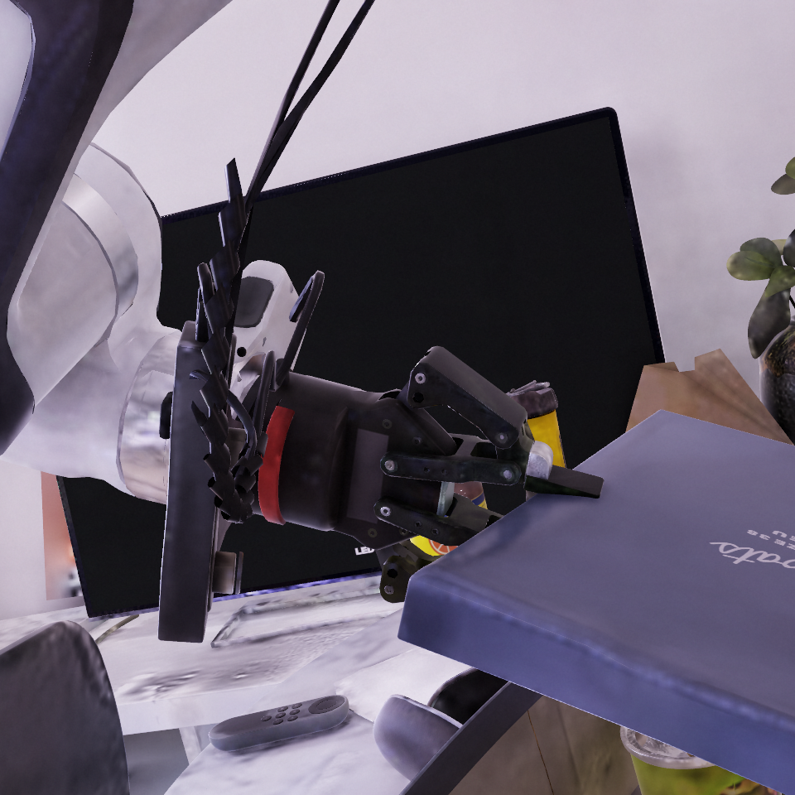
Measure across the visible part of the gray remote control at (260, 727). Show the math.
Real span: about 11.0 cm
Edges: (209, 739), (349, 707)
Apparent span = sqrt((349 - 209)^2 + (739 - 707)^2) = 144 px
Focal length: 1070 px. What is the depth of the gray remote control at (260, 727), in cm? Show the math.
Depth = focal length * real span / apparent span = 1070 * 11.0 / 144 = 81.7 cm
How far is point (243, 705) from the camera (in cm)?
135.6
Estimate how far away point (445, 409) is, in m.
1.518
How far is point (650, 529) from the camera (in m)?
0.488
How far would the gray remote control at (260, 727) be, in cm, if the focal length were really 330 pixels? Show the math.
Depth = focal length * real span / apparent span = 330 * 11.0 / 144 = 25.2 cm
